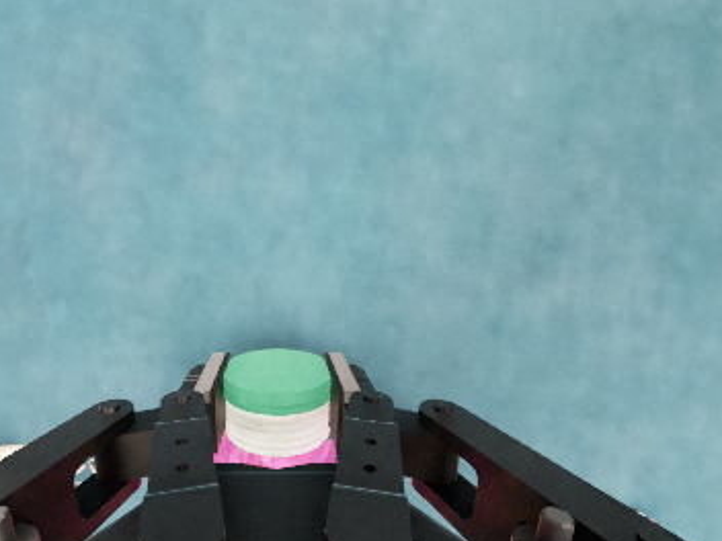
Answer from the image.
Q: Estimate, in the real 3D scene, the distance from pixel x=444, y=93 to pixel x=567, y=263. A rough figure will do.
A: Approx. 9cm.
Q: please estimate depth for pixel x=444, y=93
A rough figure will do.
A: Approx. 19cm.
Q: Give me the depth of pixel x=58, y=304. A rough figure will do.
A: Approx. 15cm.
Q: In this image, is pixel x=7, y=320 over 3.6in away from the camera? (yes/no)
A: Yes.
